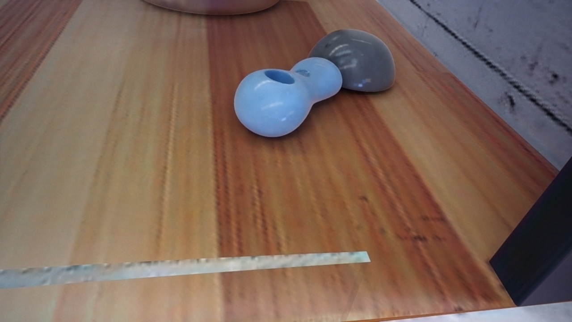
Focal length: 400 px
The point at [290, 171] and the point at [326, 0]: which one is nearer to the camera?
point at [290, 171]
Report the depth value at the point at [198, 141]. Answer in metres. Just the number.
0.118
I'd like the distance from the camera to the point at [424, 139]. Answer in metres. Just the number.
0.133
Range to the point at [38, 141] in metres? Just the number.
0.109
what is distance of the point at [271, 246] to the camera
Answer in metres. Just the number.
0.091
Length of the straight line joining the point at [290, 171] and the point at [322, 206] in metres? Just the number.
0.015
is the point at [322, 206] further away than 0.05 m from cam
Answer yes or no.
Yes
